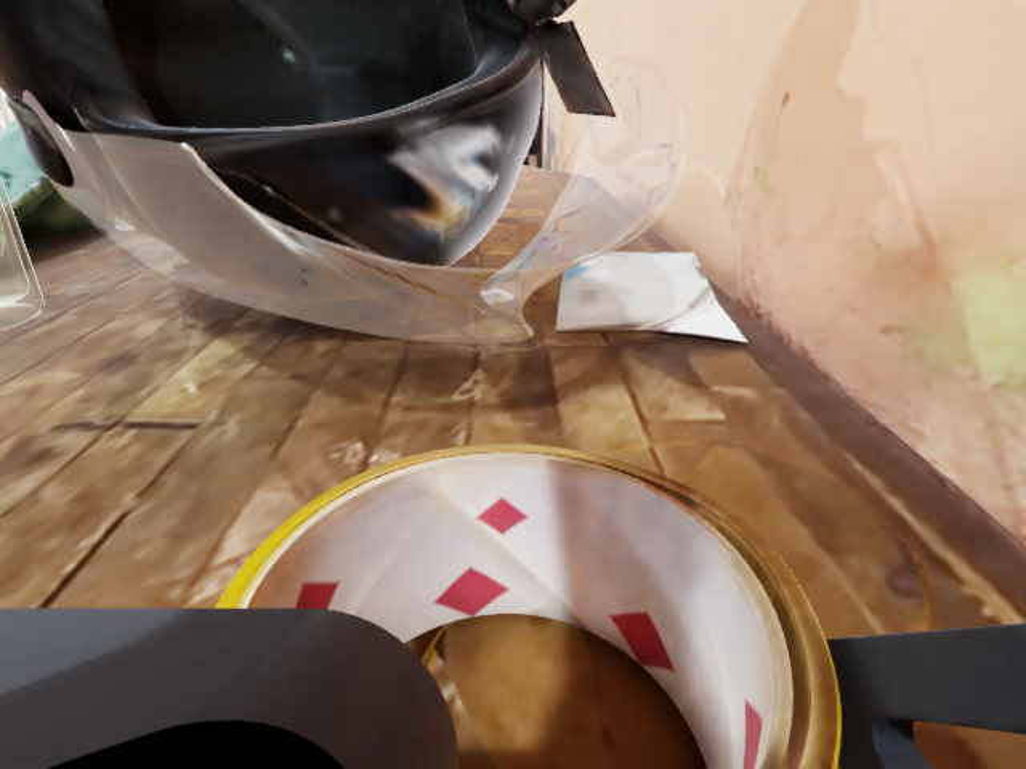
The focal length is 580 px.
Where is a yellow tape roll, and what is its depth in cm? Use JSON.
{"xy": [771, 694], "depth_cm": 7.8}
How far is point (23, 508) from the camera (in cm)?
18.5
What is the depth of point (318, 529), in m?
0.108
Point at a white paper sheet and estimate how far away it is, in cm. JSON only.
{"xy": [678, 301], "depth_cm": 35.6}
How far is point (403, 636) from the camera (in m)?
0.138
